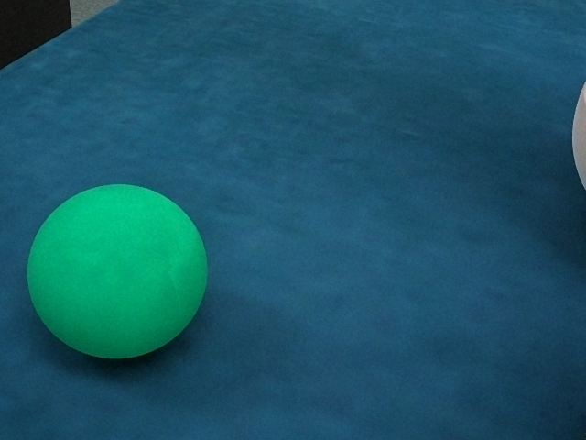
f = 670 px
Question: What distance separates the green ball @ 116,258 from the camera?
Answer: The camera is 18.7 cm from the green ball @ 116,258.

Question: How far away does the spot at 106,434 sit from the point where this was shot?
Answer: Approximately 19.8 cm.

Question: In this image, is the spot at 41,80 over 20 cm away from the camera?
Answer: yes

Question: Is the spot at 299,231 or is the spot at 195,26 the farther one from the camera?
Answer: That would be the spot at 195,26.

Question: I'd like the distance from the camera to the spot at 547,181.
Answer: I'd say 33.1 cm.

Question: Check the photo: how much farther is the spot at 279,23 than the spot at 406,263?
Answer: Roughly 17.7 cm.

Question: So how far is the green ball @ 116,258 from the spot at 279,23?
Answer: Looks like 30.1 cm.

